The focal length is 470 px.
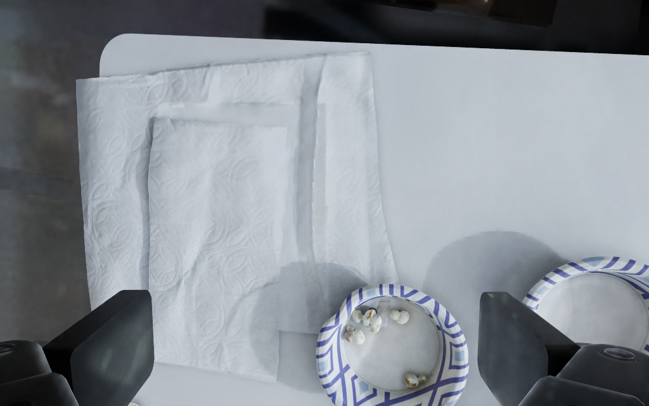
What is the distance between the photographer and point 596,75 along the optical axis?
1.430ft

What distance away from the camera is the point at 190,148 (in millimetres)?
513

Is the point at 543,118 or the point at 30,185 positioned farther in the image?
the point at 30,185

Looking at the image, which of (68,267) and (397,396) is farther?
(68,267)

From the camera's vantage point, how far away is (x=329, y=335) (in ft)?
1.55

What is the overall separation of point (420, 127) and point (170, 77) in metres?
0.27

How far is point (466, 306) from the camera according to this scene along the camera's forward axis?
0.48m

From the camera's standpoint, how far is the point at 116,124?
1.729 ft

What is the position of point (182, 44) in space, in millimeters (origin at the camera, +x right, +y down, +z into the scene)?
(-154, -171, 506)

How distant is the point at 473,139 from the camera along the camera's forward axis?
1.514 ft

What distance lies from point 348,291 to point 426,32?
868mm

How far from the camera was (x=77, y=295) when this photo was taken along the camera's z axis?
1420 mm

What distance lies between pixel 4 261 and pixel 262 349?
1314 mm

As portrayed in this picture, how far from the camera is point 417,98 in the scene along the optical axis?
467mm

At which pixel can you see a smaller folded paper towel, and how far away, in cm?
[206, 269], 52.4 cm

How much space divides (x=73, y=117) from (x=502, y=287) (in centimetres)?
131.2

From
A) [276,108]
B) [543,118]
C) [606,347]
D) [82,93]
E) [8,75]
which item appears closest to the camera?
[606,347]

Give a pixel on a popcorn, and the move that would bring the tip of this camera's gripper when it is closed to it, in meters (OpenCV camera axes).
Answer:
[370,314], offset (0.050, 0.084, 0.350)

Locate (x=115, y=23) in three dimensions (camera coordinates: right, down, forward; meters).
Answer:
(-0.583, -0.499, 1.307)
